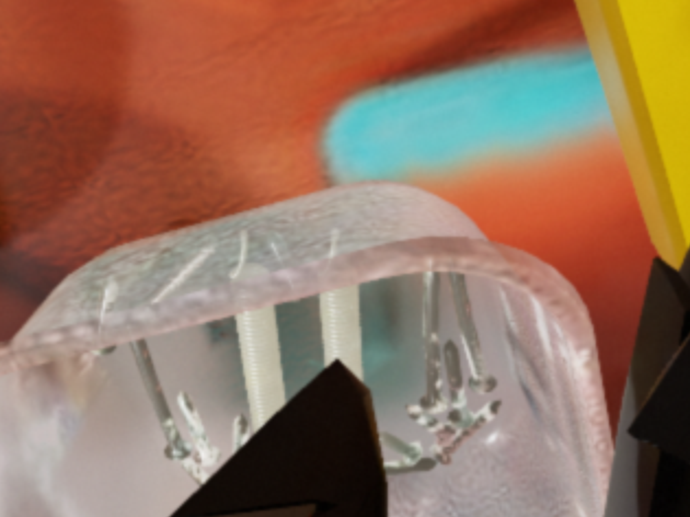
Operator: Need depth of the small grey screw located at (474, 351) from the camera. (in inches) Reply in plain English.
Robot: I'd estimate 7.2 in.
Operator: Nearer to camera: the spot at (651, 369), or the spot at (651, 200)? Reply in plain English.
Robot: Should be the spot at (651, 369).
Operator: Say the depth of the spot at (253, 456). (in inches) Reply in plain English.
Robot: It's roughly 2.4 in from the lens.
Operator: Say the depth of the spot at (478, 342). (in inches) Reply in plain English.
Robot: Its depth is about 7.2 in.
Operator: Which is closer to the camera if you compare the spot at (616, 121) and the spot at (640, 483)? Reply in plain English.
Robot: It's the spot at (640, 483).
